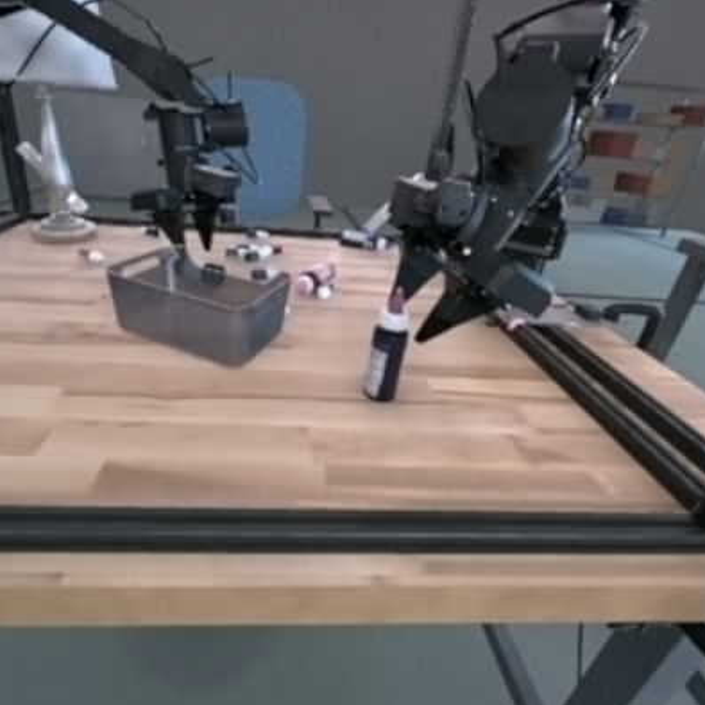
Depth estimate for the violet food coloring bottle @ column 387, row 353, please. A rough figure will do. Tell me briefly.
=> Maybe 16 inches.
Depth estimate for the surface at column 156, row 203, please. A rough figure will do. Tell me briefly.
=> Maybe 19 inches.
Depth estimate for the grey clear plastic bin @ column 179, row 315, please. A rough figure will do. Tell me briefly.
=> Maybe 17 inches.
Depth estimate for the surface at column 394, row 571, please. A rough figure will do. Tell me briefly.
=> Maybe 11 inches.
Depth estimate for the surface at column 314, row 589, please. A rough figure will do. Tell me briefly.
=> Maybe 11 inches.
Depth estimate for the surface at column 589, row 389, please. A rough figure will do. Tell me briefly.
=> Maybe 19 inches.
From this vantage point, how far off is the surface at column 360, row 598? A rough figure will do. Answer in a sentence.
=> The depth is 11 inches.
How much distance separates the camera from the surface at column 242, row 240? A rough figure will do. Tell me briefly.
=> Depth: 33 inches.
